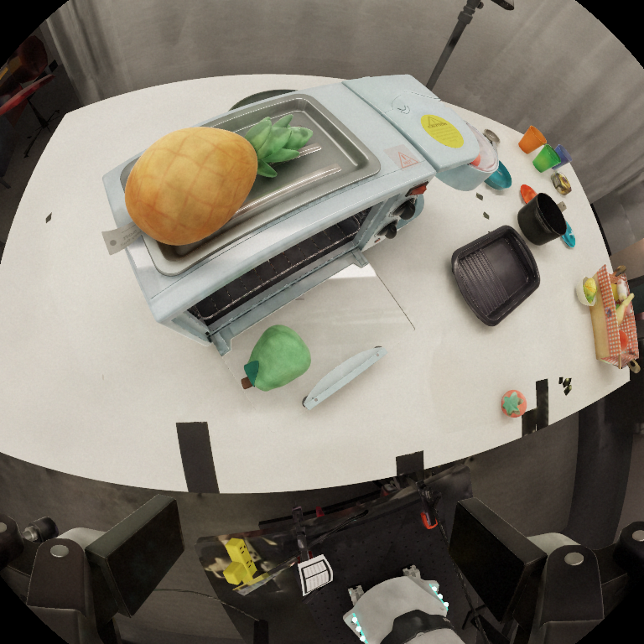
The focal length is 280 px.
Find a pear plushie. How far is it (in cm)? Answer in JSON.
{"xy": [274, 347], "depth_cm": 30.1}
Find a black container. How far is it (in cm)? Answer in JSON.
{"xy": [543, 211], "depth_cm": 52.1}
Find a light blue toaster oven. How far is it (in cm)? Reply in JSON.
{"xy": [353, 314], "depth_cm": 38.3}
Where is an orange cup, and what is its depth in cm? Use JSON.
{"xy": [535, 141], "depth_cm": 56.8}
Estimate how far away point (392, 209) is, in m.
0.302
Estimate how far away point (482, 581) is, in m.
0.041
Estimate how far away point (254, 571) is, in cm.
34.1
